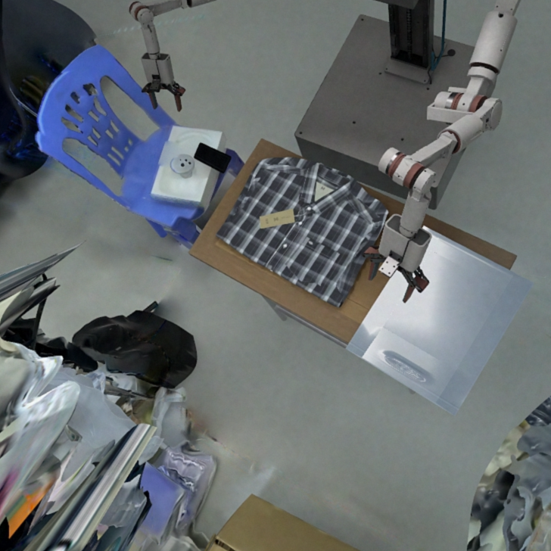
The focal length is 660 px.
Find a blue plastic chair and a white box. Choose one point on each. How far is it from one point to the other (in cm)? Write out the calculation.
Blue plastic chair: pixel (147, 154), depth ≈ 249.6 cm
White box: pixel (177, 135), depth ≈ 240.4 cm
Offset in the image plane ≈ 13.9 cm
Depth offset = 249.6 − 240.4 = 9.2 cm
Straight-line distance = √(offset in the image plane² + depth offset²) = √(13.9² + 9.2²) = 16.7 cm
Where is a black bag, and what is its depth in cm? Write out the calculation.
Position in the image: (165, 342)
Edge pixels: (79, 328), (196, 361)
Size in the image = √((196 − 79)² + (361 − 328)²) = 122 px
True size ≈ 47.0 cm
Depth = focal length × true size ÷ size in the image = 660 × 47.0 ÷ 122 = 254.3 cm
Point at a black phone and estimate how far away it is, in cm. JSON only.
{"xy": [217, 160], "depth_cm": 232.7}
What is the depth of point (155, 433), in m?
2.504
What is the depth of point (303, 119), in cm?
241.3
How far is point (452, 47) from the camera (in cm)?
238.3
